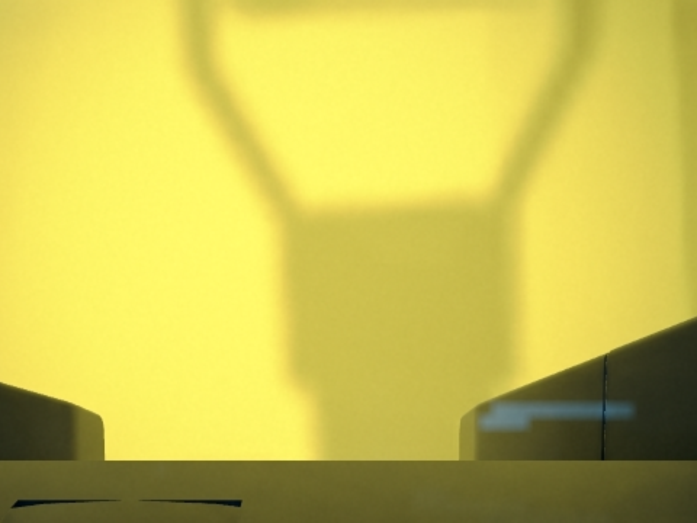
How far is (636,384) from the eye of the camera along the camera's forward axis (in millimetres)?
76

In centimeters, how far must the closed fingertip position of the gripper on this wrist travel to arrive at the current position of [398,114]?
14.1

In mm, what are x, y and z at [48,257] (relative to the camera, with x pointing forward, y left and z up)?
(275, 79, 1)

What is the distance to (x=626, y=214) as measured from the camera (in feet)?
0.844

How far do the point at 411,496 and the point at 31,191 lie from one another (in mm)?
256

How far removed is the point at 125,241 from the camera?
0.893 ft

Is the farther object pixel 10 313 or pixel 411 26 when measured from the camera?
pixel 10 313

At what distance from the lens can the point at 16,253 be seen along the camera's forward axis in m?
0.276

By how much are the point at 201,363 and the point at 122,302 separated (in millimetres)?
26

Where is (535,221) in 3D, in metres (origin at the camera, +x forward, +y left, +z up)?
(0.260, -0.046, 0.010)

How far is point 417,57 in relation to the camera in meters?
0.256

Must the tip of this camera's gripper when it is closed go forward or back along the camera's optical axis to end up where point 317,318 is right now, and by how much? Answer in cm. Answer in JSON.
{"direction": "forward", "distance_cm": 13.7}

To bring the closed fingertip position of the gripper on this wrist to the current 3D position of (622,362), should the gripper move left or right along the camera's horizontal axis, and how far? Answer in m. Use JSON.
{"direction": "right", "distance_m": 0.029}

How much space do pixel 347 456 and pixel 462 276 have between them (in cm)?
5.6

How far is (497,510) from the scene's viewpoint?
31mm

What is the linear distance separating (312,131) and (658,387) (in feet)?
0.645

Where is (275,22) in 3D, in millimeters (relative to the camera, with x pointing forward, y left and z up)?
(259, 18, 59)

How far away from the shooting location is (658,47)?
9.84 inches

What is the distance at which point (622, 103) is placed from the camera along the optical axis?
0.830 feet

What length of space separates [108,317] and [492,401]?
0.600 feet

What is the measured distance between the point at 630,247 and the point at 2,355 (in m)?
0.166

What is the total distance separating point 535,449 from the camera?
9.8 centimetres

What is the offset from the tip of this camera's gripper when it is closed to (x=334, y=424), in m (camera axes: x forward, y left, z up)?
(0.141, -0.005, -0.019)

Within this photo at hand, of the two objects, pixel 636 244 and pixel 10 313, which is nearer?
pixel 636 244
